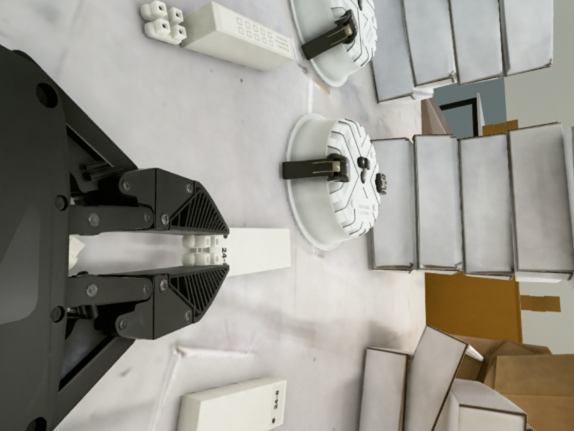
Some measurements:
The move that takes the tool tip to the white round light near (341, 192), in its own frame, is 7 cm right, 5 cm up and 14 cm forward.
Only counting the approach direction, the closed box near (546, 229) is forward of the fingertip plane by 28 cm.
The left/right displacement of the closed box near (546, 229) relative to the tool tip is 33 cm right.
